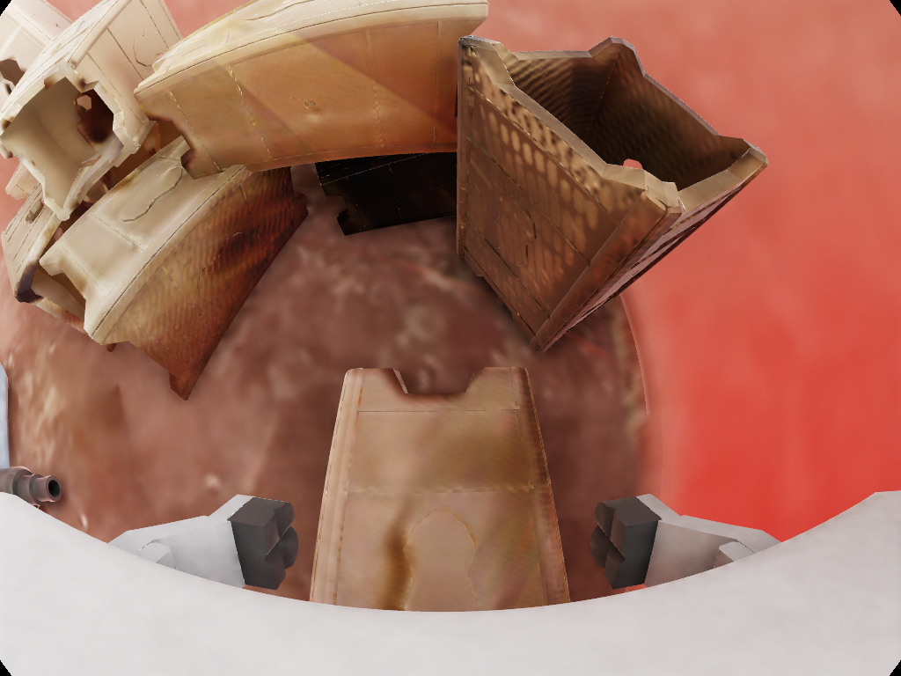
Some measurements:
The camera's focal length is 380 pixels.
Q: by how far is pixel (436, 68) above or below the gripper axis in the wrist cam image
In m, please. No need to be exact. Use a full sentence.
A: Looking through the wrist camera, the vertical separation between the gripper's forward line and pixel (436, 68) is 0.14 meters up.
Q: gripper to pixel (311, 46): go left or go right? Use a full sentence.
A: For alignment with pixel (311, 46), the direction of travel is left.
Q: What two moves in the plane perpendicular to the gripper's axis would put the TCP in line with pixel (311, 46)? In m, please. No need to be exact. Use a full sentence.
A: The in-plane displacement from the gripper axis to pixel (311, 46) amounts to 0.04 meters left and 0.14 meters up.
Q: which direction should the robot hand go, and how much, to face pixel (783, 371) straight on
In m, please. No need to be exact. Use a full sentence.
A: Aligning the claw with pixel (783, 371) in the gripper's own frame takes 0.13 meters right and 0.04 meters up.
